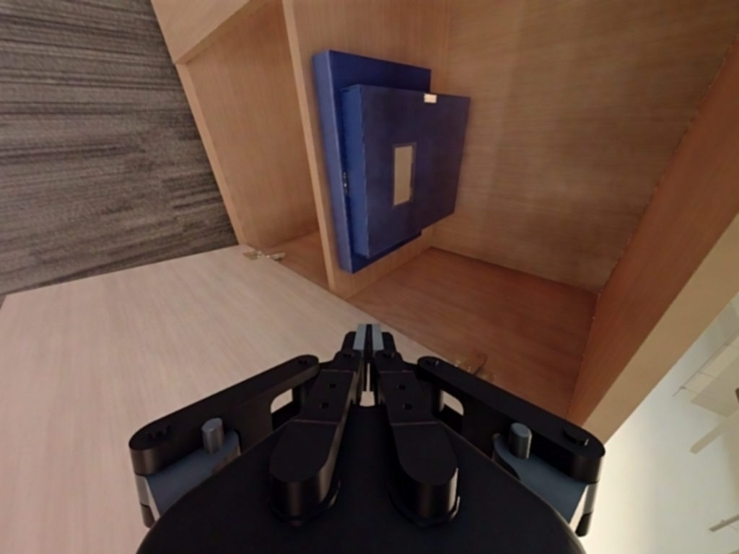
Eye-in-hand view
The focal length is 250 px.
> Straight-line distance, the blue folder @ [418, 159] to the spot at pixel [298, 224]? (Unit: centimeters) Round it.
About 53 cm.
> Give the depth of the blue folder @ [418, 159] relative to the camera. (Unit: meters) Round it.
Depth: 0.43 m.
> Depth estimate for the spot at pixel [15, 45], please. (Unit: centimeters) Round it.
Looks like 42 cm.
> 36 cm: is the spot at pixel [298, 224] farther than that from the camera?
Yep
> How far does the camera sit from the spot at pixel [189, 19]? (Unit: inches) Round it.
Maybe 16 in.
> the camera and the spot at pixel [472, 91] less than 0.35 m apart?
Nope
